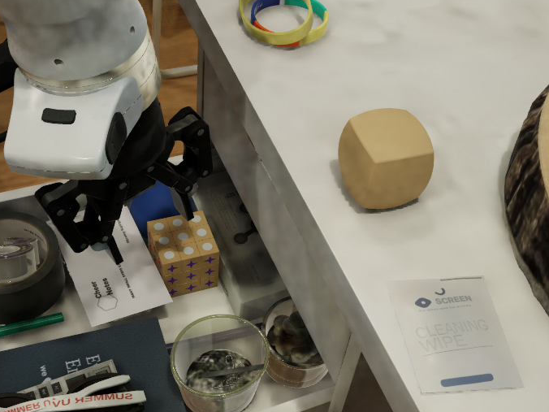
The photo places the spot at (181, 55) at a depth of 186.0 cm.
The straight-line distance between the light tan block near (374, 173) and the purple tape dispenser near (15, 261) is 36.8 cm.
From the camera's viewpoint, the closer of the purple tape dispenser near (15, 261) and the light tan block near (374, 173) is the light tan block.
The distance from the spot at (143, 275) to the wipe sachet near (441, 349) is 36.7 cm.
